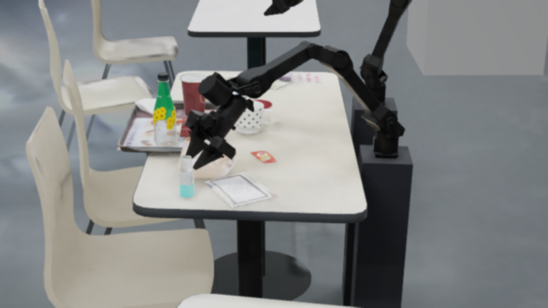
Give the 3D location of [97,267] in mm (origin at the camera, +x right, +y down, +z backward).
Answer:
(-507, 327, -2541)

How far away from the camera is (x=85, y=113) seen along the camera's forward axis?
3.84 metres

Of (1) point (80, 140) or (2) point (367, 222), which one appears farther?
(1) point (80, 140)

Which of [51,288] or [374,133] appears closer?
[51,288]

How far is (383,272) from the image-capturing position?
259.4 cm

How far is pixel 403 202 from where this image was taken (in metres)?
2.51

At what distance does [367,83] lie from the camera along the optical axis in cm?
289.5

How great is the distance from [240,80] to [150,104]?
66.0 centimetres

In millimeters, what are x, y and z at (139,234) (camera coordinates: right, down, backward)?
(-413, 248, -2715)

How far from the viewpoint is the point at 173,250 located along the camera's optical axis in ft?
8.56

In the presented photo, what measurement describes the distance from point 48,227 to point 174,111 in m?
0.48

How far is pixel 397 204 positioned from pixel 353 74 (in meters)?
0.41

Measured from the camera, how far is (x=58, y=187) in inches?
97.95

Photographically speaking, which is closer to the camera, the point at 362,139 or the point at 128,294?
the point at 128,294

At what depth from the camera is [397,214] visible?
252.3 centimetres

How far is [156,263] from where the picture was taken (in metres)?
2.54

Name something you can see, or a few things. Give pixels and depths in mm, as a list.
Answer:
- red condiment packet (269, 157): 2464 mm
- dark grey tray (129, 122): 2682 mm
- flat white rectangular packet (233, 185): 2291 mm
- small sanitizer bottle (187, 192): 2214 mm

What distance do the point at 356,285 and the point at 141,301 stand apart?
2.140 ft
